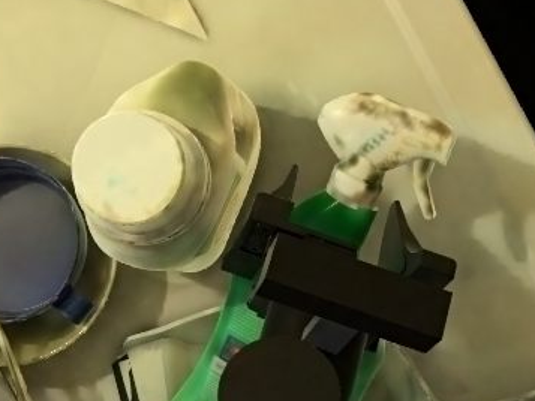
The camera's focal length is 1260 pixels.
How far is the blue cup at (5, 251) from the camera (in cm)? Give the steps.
Physical size: about 10.8 cm
Edges: (5, 157), (5, 323)
Size in the image = 323 - 157 = 166 px
Depth = focal length * physical size / size in the image = 1260 * 10.8 / 166 = 82.0 cm
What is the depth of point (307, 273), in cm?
60.2
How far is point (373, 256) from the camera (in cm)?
85.6
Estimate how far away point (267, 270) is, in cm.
59.8
